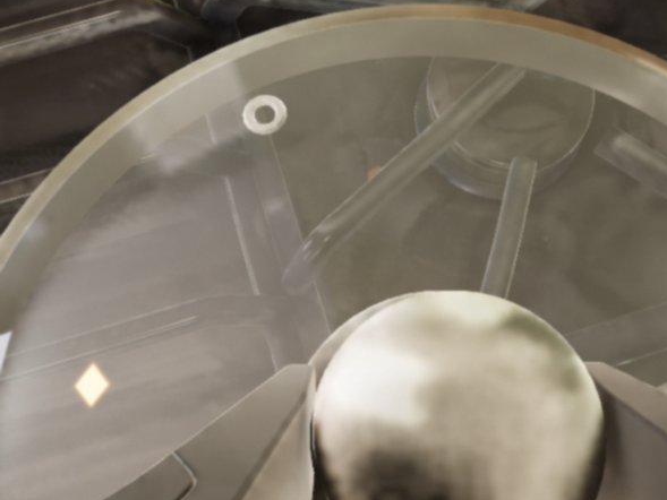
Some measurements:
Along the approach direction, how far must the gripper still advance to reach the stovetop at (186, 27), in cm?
19.8 centimetres in the pointing direction.
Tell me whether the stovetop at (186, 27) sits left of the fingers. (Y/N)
Y.
